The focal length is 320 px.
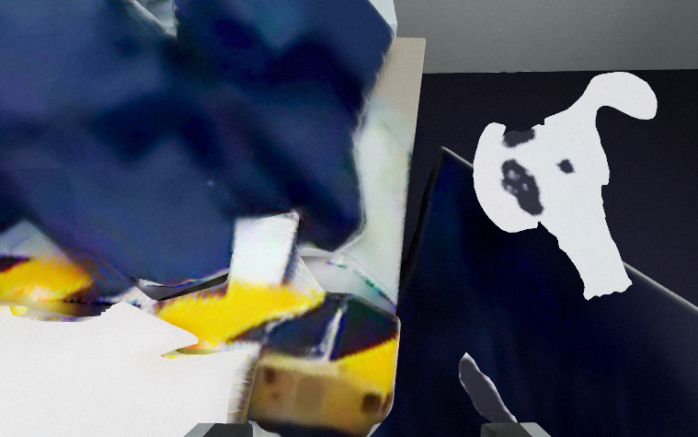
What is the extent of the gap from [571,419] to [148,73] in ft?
1.549

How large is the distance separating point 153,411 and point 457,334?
242 mm

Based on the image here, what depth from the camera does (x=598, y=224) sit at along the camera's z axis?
34.0 centimetres

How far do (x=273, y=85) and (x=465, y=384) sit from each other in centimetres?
33.2

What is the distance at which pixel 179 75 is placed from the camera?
1.038 feet

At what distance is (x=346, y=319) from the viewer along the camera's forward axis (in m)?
0.249

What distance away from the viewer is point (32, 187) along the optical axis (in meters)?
0.283

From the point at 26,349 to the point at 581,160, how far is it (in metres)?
0.522

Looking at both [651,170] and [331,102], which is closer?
[331,102]

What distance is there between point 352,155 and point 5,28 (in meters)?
0.325

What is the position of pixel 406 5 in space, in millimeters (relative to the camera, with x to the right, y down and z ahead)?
(298, -1080, 1667)

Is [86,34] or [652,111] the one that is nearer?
[86,34]

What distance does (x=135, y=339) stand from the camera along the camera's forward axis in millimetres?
228

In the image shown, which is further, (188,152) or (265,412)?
(188,152)

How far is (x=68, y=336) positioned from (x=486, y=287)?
0.358m

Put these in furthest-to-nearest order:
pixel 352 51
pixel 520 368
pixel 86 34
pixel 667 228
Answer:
pixel 667 228
pixel 352 51
pixel 86 34
pixel 520 368

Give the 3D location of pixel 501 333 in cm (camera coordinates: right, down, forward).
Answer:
(14.6, 11.0, 29.9)

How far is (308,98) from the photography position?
38.0 cm

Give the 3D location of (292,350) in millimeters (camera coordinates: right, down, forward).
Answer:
(-41, 98, 242)

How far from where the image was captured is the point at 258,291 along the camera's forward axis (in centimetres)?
25.7

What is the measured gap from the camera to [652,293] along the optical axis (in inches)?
15.90

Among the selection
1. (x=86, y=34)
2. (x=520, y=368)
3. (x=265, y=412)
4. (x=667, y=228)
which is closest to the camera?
(x=265, y=412)

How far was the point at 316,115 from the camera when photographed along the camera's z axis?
375 millimetres
